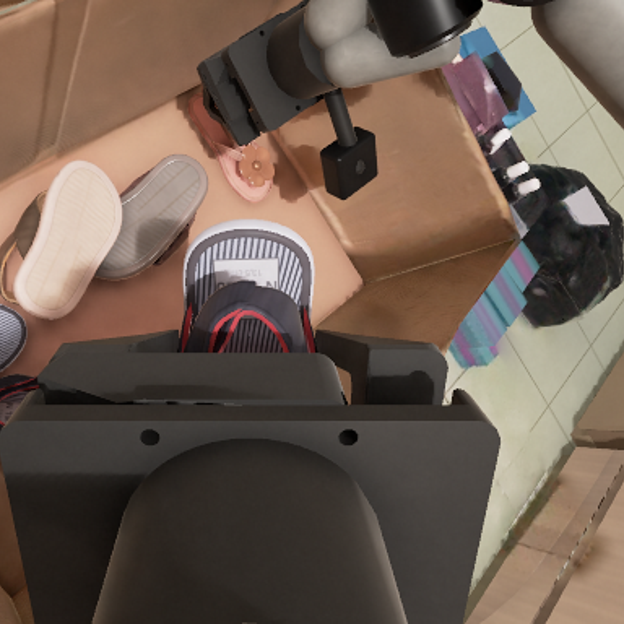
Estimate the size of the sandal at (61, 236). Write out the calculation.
Actual size ≈ 13.1 cm
Opposite edges: (20, 305), (102, 169)
Size in the image = sqrt((102 - 20)^2 + (305 - 169)^2) = 159 px
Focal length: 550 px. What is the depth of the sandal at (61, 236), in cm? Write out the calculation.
Depth = focal length * actual size / size in the image = 550 * 13.1 / 159 = 45.3 cm
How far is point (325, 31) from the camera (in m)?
0.342
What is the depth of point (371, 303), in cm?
54.9
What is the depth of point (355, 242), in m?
0.602
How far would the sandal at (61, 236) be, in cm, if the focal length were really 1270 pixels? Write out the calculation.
Depth = focal length * actual size / size in the image = 1270 * 13.1 / 159 = 104.6 cm
